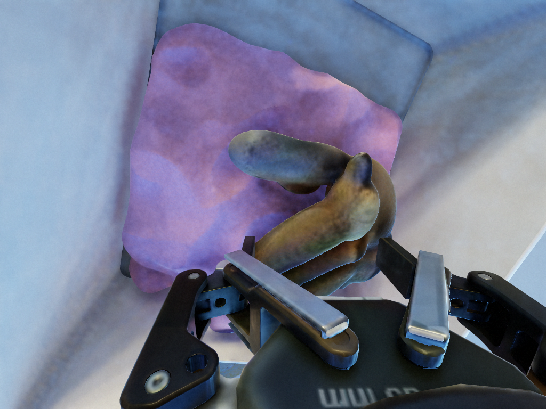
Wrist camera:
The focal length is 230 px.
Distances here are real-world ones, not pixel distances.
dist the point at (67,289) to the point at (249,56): 22.4 cm
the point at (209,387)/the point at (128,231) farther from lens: the point at (128,231)
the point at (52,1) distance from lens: 9.8 cm
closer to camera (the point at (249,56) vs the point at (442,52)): the point at (249,56)
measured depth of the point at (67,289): 17.0 cm
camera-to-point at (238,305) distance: 10.9 cm
